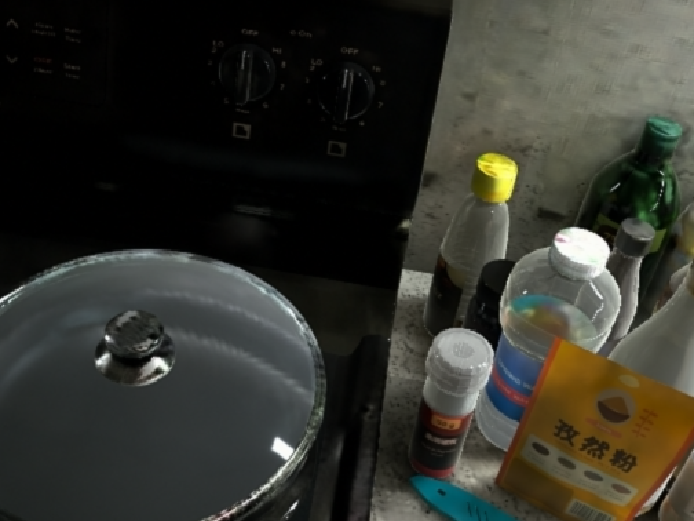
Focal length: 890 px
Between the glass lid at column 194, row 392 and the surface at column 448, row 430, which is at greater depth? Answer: surface at column 448, row 430
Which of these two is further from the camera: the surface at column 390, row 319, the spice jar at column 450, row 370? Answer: surface at column 390, row 319
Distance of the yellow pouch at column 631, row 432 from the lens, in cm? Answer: 66.3
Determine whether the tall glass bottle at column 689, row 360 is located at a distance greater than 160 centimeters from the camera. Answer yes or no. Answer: No
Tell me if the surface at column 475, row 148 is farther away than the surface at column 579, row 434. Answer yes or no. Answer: Yes
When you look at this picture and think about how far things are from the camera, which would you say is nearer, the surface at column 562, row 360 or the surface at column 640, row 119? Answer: surface at column 562, row 360
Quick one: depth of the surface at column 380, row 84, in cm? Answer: 68.6
